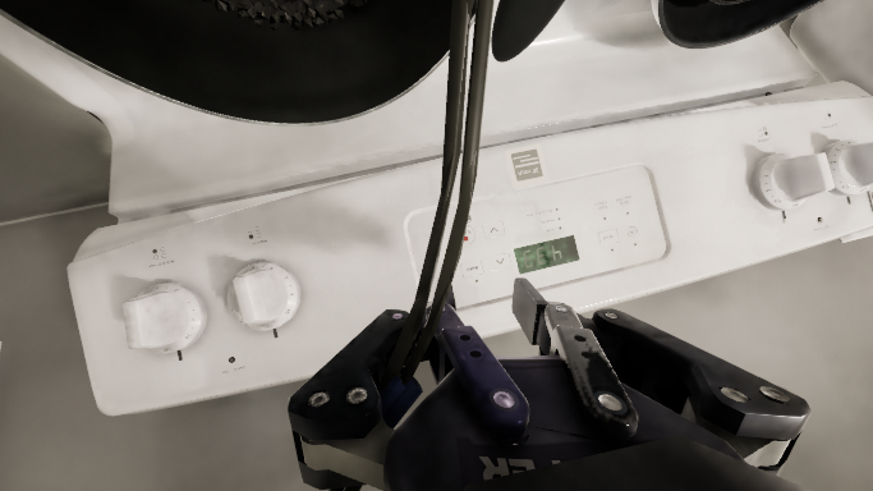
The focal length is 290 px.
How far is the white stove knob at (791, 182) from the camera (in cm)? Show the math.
Real span ≈ 5.0 cm
Edge pixels: (783, 153), (798, 206)
Span in pixels = √((798 − 783)² + (206 − 153)²) = 55 px
Depth = focal length × real span / span in pixels = 290 × 5.0 / 55 = 26.4 cm
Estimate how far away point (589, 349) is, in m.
0.089
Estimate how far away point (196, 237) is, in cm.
23.0
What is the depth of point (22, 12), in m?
0.119
